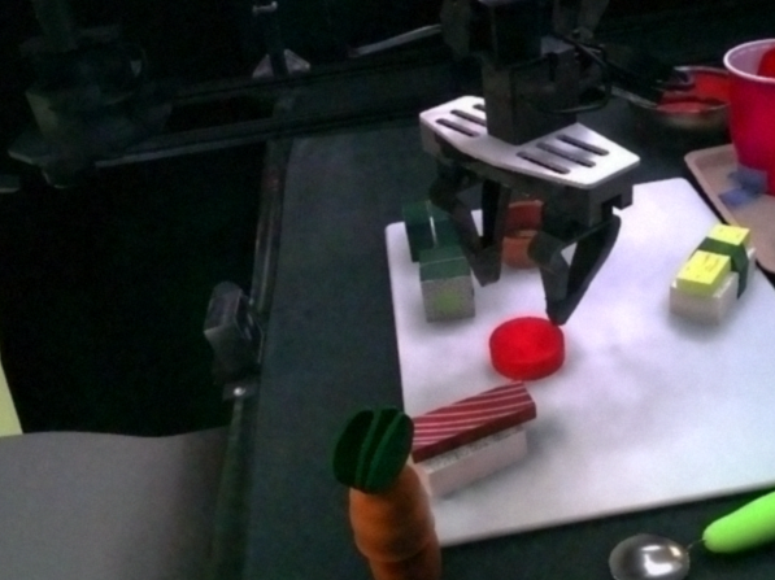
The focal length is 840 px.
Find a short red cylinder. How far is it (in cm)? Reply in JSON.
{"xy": [532, 350], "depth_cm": 54.7}
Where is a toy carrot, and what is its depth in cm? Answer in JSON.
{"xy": [406, 524], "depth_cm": 38.7}
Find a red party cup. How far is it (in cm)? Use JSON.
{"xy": [765, 114], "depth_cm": 66.8}
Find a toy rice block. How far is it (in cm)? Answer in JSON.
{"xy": [435, 482], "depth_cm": 46.6}
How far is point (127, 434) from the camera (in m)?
1.45
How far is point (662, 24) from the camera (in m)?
1.14
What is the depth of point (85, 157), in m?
0.93
